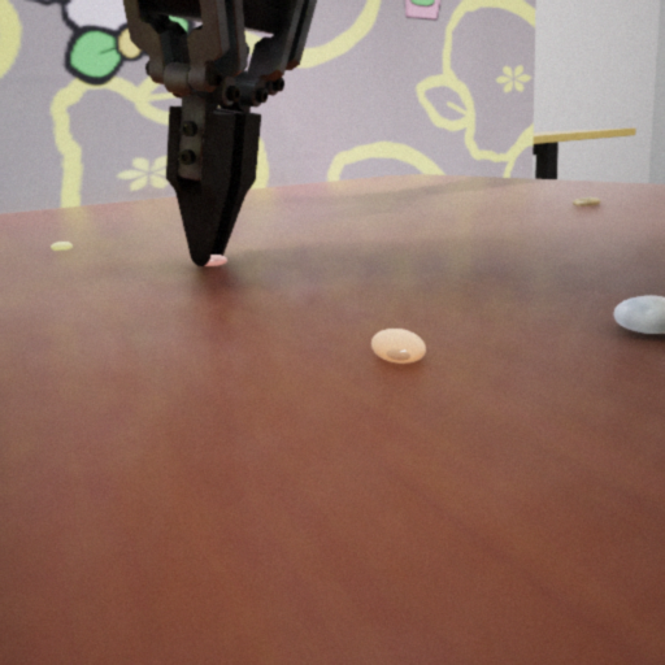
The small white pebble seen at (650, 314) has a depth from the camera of 0.152 m.
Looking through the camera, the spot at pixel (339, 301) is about 0.204 m away.
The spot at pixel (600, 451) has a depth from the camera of 0.103 m.
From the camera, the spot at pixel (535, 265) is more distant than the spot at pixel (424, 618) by 0.166 m.
